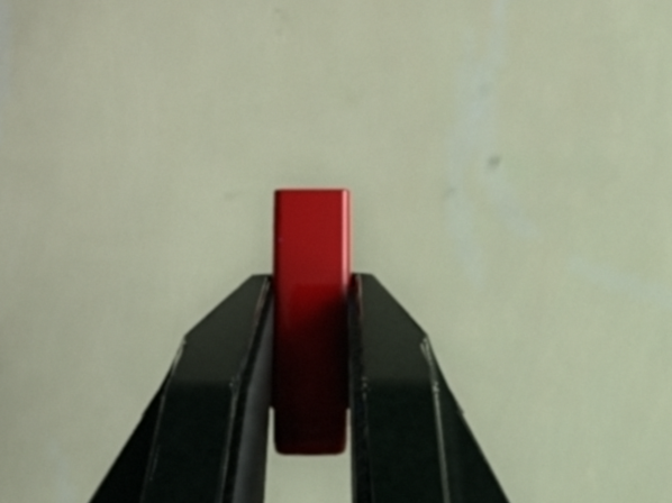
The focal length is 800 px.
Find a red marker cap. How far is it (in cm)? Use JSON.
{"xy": [316, 365], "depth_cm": 10.5}
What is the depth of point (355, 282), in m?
0.108
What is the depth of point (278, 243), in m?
0.108
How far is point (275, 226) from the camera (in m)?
0.109
